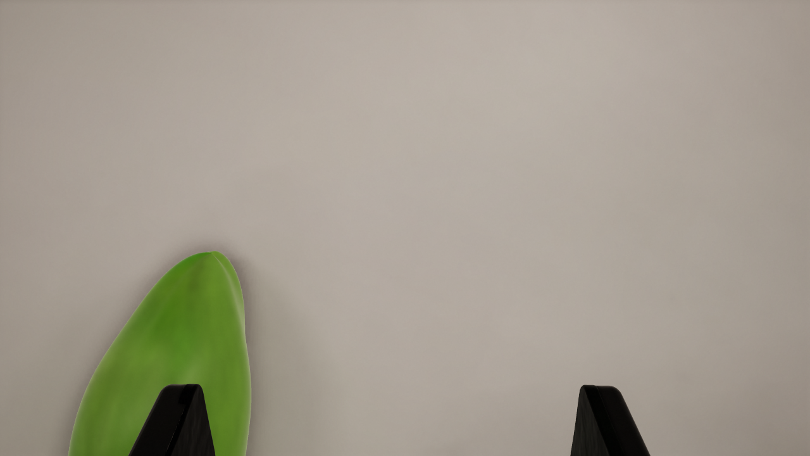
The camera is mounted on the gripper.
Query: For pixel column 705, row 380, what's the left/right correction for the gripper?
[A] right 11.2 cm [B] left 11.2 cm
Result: [A]
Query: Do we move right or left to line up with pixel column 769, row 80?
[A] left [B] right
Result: [B]
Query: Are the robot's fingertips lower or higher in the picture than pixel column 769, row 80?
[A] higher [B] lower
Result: [B]
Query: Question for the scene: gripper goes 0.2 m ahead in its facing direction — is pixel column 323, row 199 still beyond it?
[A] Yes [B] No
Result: [B]
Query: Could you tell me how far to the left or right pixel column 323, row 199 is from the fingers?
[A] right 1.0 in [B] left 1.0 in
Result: [B]
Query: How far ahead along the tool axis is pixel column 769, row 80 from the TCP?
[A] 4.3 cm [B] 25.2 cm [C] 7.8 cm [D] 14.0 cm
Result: [D]
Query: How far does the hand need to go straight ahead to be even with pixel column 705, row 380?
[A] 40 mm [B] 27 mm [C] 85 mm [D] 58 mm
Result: [C]
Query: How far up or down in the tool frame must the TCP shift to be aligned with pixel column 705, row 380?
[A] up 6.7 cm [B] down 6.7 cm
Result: [B]
